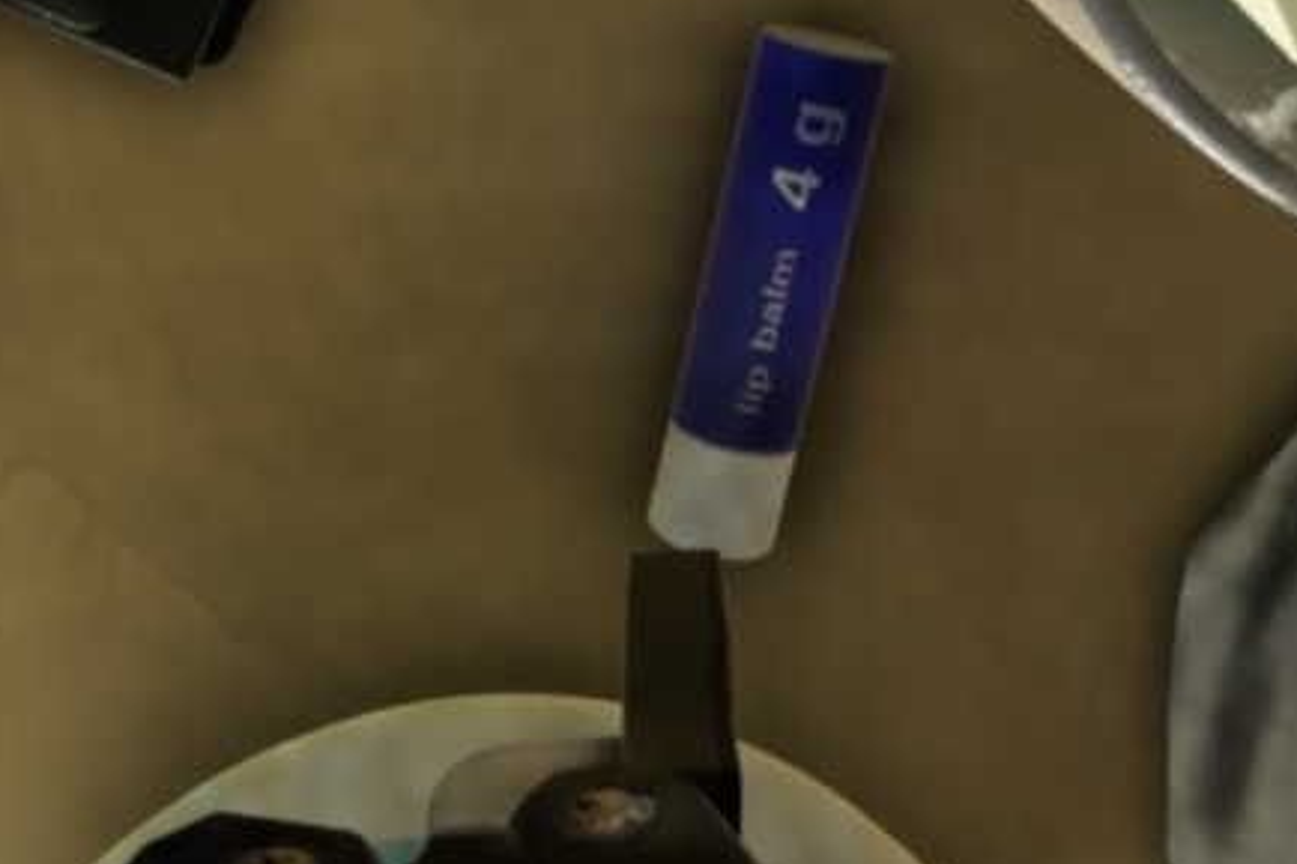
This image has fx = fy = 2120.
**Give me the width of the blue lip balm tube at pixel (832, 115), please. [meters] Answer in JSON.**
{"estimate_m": 0.016}

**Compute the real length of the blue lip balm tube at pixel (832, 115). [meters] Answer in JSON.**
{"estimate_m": 0.048}

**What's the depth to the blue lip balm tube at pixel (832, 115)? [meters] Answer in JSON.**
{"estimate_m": 0.258}

